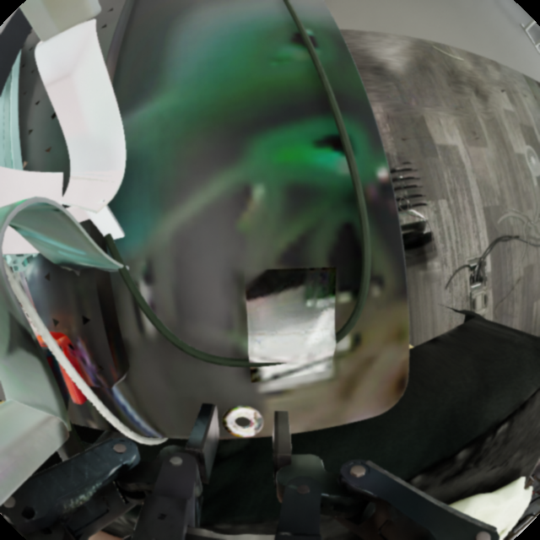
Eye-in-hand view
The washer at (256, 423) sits 11 cm from the camera.
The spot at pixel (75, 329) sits 10 cm from the camera.
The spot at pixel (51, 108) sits 9 cm from the camera.
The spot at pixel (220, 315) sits 11 cm from the camera.
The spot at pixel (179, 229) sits 11 cm from the camera.
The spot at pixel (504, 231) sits 93 cm from the camera.
